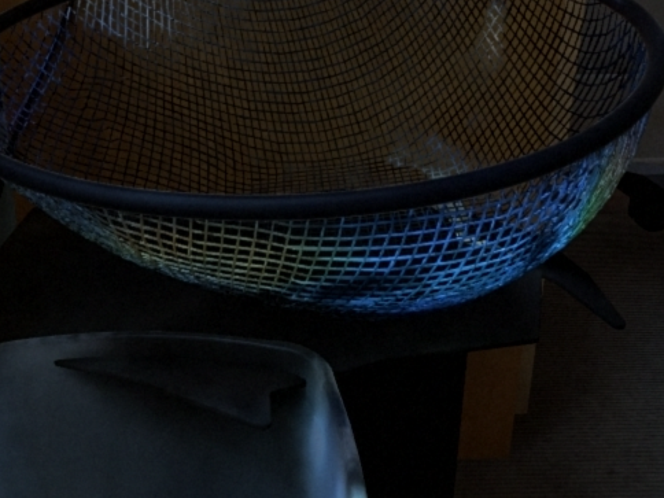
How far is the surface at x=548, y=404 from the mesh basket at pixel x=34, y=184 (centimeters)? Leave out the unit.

71.7

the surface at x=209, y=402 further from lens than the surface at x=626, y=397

no

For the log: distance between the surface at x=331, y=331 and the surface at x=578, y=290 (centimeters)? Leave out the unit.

16.8

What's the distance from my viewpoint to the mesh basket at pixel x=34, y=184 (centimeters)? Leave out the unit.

38.7

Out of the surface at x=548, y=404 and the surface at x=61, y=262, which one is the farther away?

surface at x=548, y=404

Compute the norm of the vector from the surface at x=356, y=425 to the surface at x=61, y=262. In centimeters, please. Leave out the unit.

22.0

